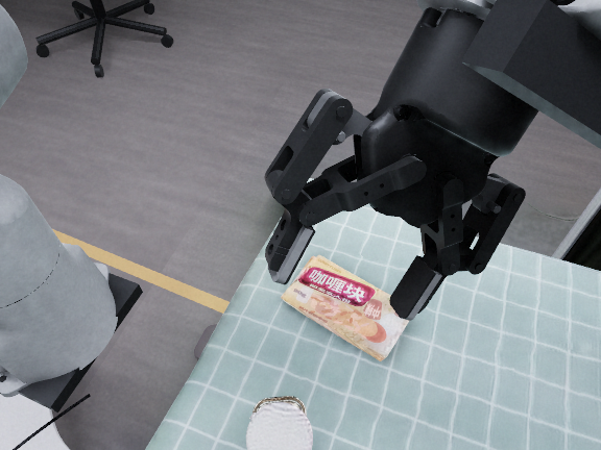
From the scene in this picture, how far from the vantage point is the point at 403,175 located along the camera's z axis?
9.21 inches

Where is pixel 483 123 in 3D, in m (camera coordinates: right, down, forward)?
(0.084, -0.046, 0.212)

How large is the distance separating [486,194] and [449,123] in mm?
77

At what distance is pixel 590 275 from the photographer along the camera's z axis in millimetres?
632

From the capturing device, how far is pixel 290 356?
0.558 metres

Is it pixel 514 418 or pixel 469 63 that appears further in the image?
pixel 514 418

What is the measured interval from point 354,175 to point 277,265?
67 mm

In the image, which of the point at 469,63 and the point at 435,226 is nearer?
the point at 469,63

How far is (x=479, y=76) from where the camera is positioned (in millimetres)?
206

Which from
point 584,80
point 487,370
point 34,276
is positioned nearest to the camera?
point 584,80

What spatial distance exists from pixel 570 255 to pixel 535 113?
88.5 cm

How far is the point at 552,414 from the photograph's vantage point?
51.8 cm

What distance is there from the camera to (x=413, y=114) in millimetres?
229

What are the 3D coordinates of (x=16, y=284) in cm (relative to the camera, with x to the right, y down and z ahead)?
(-26.2, 5.5, 42.2)

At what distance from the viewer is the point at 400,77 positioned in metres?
0.229

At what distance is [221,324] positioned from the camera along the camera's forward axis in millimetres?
586

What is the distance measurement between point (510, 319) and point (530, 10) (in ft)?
1.682

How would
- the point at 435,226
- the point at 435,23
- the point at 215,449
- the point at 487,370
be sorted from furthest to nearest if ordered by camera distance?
the point at 487,370
the point at 215,449
the point at 435,226
the point at 435,23

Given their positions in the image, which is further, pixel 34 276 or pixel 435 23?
pixel 34 276

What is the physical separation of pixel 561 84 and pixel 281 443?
0.323m

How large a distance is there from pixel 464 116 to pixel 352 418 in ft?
1.315

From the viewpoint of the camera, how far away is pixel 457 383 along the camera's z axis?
539 mm

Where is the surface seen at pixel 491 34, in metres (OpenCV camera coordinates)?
(0.069, -0.069, 0.168)
